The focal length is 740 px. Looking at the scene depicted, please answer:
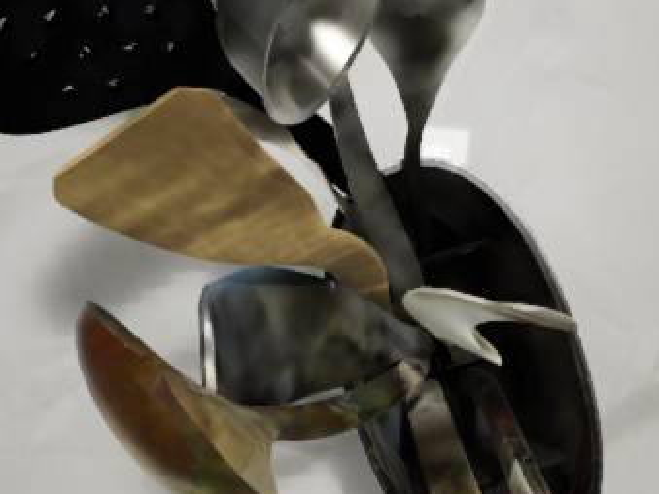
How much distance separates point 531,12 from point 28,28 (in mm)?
359

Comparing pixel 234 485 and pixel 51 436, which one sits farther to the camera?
pixel 51 436

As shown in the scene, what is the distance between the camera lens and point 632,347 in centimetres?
47.5

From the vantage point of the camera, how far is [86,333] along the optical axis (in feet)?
0.63

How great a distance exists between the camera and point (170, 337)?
1.604ft

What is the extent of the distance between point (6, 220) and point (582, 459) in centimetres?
39.0

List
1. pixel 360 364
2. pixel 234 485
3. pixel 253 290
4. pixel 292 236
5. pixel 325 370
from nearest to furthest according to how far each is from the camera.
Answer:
pixel 234 485 < pixel 292 236 < pixel 253 290 < pixel 325 370 < pixel 360 364

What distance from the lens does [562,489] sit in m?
0.37

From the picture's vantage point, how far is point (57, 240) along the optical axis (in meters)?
0.50

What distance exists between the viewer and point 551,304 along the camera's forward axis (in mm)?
353

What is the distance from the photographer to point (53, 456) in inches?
19.19

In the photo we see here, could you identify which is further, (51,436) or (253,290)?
(51,436)

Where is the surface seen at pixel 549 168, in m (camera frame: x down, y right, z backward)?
(-0.050, 0.140, -0.484)

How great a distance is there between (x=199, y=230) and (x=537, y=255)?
0.17 meters

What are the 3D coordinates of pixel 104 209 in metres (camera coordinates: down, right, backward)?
(-0.011, -0.064, -0.208)

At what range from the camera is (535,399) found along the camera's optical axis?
0.44 meters

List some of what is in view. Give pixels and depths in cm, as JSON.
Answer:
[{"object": "large metal spoon", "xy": [415, 59], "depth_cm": 29.1}, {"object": "white utensil", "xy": [455, 331], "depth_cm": 32.6}, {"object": "wooden turner", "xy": [150, 164], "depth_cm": 20.1}, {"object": "round wooden spoon", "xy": [195, 465], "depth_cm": 17.8}, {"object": "dark grey turner", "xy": [292, 352], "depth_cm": 31.4}]

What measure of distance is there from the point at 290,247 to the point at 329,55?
0.07m
